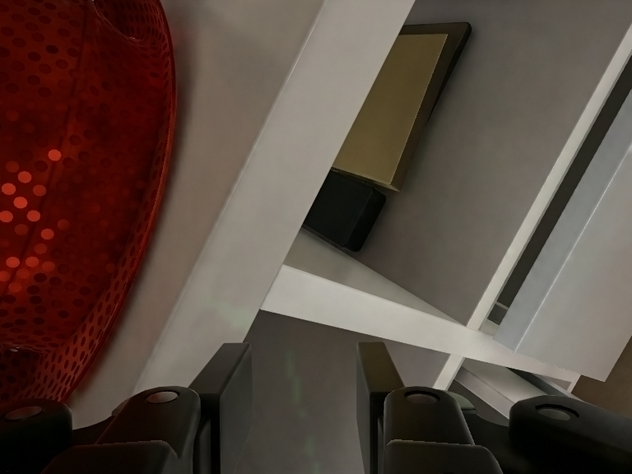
Weighing the spot at pixel (39, 313) against the spot at pixel (576, 275) for camera distance, the nearer is the spot at pixel (39, 313).
When the spot at pixel (525, 239) and the spot at pixel (87, 131) are compared by camera distance, the farther is the spot at pixel (525, 239).
The camera sees the spot at pixel (177, 191) at a depth of 7.1 inches.
The camera depth at the spot at pixel (67, 47) is 7.6 inches.
A string stretched from the spot at pixel (525, 239) to the spot at pixel (576, 275) would measure 1.8 inches.
Measured from the camera, the spot at pixel (509, 241) is 11.4 inches away.
The actual distance between the spot at pixel (67, 47) and the spot at pixel (177, 191) is close to 3.3 inches.
Taking depth into account, the spot at pixel (509, 241) and the spot at pixel (39, 313) are 10.7 inches apart.
